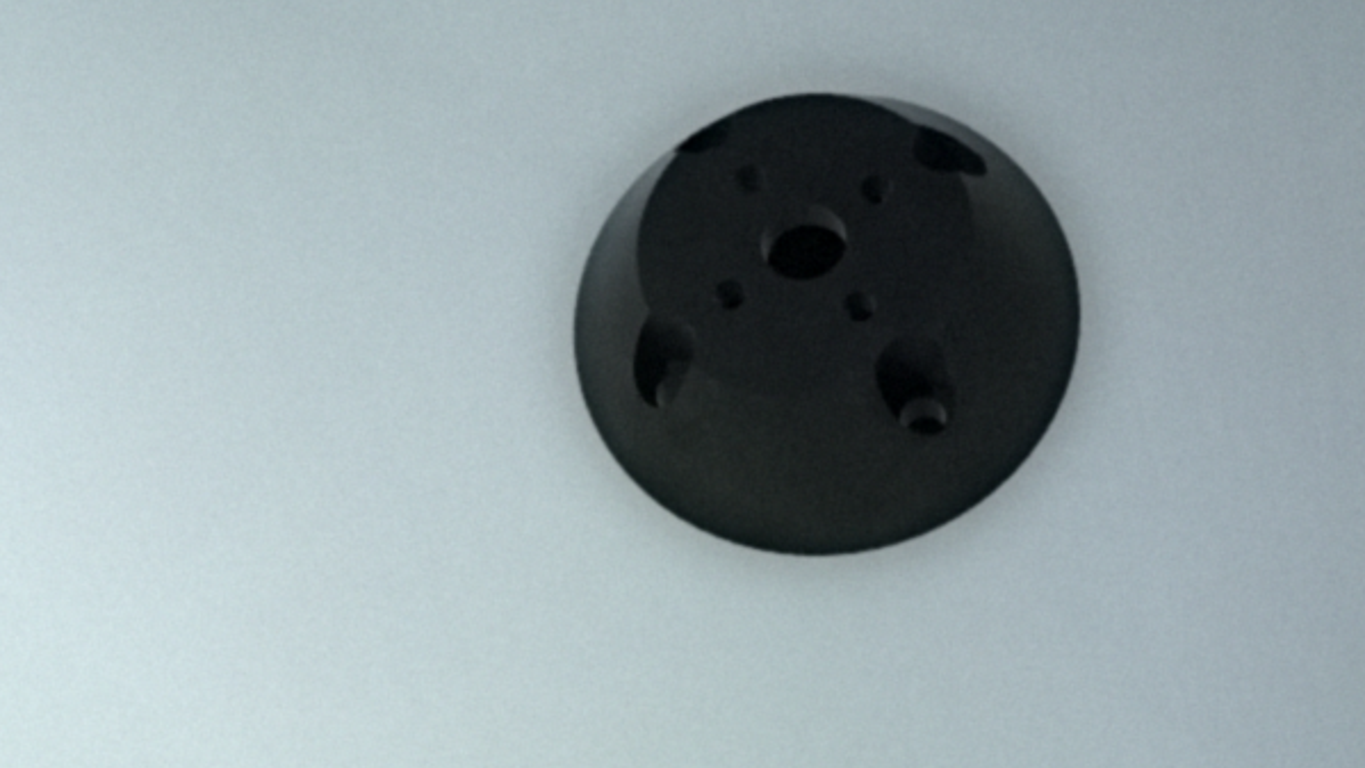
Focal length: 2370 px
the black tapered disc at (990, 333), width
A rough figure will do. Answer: Approximately 3 inches
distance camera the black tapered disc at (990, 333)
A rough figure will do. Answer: Approximately 13 inches
